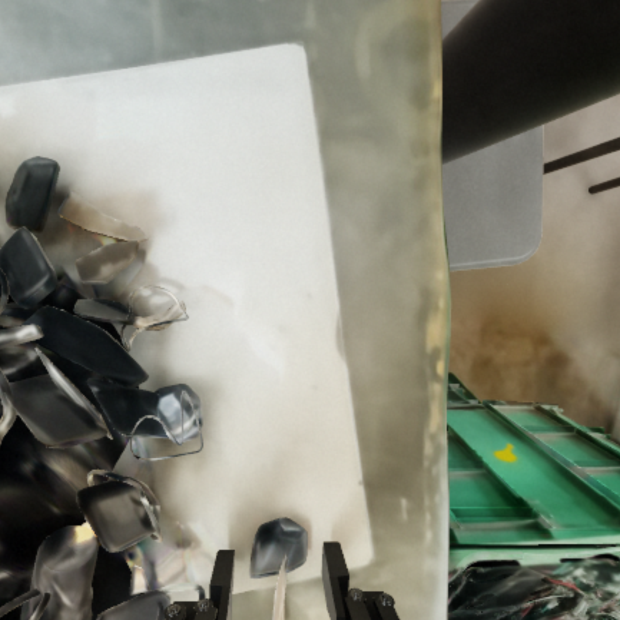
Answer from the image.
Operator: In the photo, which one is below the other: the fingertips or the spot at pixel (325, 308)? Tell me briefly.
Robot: The fingertips appear below the spot at pixel (325, 308) in the photo.
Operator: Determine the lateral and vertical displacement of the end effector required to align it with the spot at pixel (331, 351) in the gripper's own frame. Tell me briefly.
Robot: Go 23 mm to the right and 91 mm up.
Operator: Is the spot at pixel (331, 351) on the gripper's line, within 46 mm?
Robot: no
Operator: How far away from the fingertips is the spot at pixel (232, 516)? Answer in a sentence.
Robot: The straight-line distance between the gripper tips and the spot at pixel (232, 516) is 28 mm.
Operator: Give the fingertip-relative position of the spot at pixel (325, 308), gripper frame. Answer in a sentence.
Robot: The hand-frame displacement from the fingertips to the spot at pixel (325, 308) is 20 mm to the right, 109 mm up and 5 mm forward.
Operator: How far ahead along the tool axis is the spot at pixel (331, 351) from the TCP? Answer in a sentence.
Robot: Only counting the approach direction, the spot at pixel (331, 351) is forward of the fingertip plane by 6 mm.
